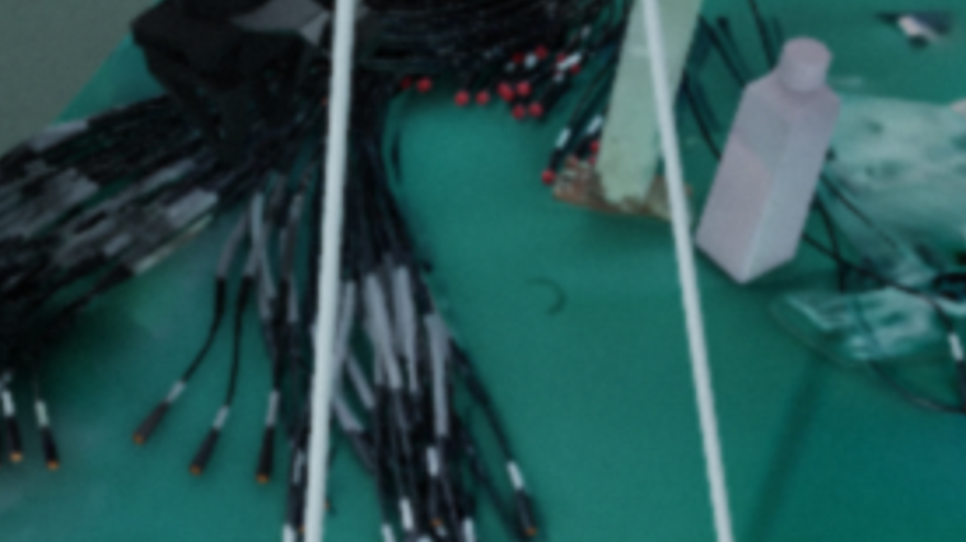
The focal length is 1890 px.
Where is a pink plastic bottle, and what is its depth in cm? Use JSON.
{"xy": [771, 113], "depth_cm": 122.5}
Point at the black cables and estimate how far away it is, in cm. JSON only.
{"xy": [516, 85], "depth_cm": 142.9}
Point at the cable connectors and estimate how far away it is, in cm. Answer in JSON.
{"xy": [264, 463], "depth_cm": 118.1}
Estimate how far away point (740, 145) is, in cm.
126.1
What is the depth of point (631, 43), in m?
1.263
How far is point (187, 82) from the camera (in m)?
1.073
